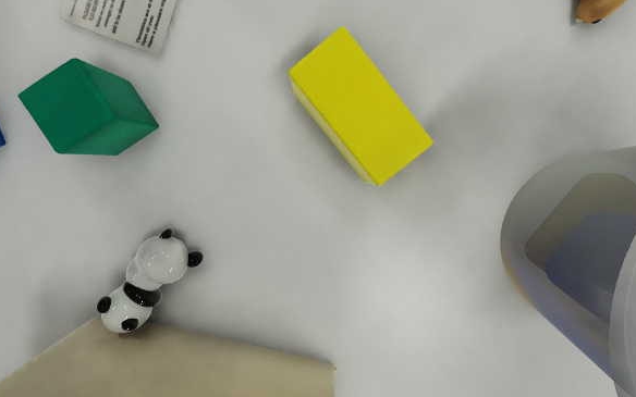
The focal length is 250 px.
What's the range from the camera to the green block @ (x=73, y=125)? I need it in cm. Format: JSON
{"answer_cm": 10.0}
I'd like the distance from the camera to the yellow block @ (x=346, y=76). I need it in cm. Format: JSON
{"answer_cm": 9.5}
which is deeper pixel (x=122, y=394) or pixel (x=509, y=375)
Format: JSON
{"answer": "pixel (x=509, y=375)"}
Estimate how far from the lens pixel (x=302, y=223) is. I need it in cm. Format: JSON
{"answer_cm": 13.5}
